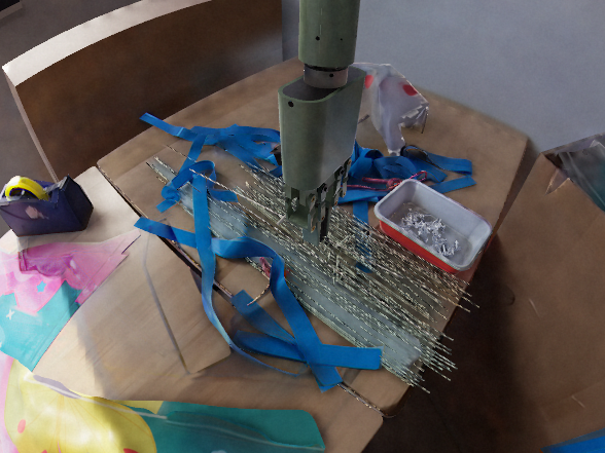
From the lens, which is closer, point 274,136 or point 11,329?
point 11,329

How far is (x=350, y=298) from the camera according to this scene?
43.0cm

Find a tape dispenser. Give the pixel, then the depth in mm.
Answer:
(67,217), 499 mm

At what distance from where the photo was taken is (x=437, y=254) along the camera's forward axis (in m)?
0.425

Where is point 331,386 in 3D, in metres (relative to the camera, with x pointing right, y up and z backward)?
(0.033, -0.188, -0.354)

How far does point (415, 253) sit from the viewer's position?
0.474m

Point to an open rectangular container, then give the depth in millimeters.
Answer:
[399, 215], 531 millimeters

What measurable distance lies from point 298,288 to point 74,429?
356 millimetres

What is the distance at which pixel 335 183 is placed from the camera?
356 millimetres

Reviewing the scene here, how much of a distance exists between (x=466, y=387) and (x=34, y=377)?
798mm

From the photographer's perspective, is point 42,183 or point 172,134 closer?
point 42,183

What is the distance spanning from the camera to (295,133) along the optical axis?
0.846 ft

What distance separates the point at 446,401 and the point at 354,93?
775mm

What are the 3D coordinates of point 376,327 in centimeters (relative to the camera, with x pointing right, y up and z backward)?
(9.3, -12.9, -39.9)

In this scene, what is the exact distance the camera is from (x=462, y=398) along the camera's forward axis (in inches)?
24.59

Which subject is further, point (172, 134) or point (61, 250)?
point (172, 134)

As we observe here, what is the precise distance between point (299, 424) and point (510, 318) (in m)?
0.374

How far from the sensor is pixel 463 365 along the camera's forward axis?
601 mm

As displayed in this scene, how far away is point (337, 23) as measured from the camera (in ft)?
0.681
